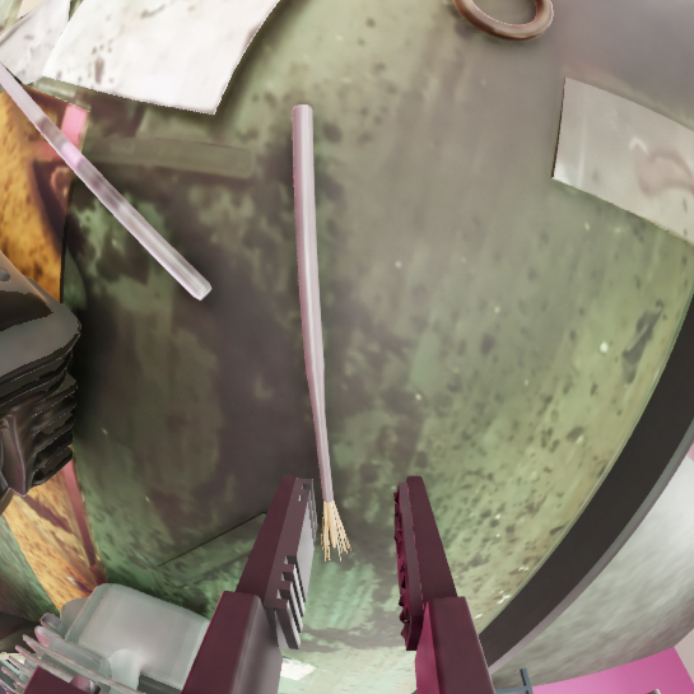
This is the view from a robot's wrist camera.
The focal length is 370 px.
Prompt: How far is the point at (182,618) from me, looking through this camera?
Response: 12.8 cm

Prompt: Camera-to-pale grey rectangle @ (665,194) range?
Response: 7.4 cm

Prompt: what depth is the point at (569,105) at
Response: 7.0 cm

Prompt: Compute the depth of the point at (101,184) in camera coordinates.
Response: 7.9 cm

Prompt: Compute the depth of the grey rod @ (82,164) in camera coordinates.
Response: 7.7 cm

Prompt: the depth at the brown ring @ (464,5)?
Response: 6.2 cm

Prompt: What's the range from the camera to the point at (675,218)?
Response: 7.5 cm

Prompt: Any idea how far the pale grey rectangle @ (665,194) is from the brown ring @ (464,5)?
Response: 7.7 cm

